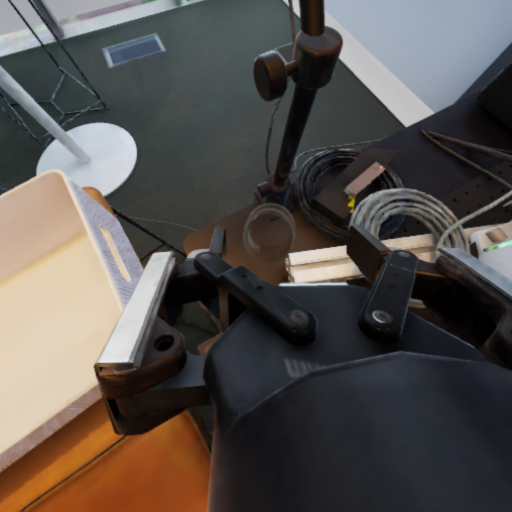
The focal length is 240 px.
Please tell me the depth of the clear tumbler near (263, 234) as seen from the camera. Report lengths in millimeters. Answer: Roughly 286 mm.
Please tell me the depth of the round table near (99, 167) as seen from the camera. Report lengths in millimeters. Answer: Roughly 1397 mm.
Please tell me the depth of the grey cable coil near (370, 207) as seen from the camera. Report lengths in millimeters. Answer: Roughly 288 mm.
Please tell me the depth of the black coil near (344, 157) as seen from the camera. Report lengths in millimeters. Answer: Roughly 396 mm.
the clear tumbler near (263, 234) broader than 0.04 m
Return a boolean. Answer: True
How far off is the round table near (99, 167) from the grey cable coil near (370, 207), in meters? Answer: Roughly 1.522 m.
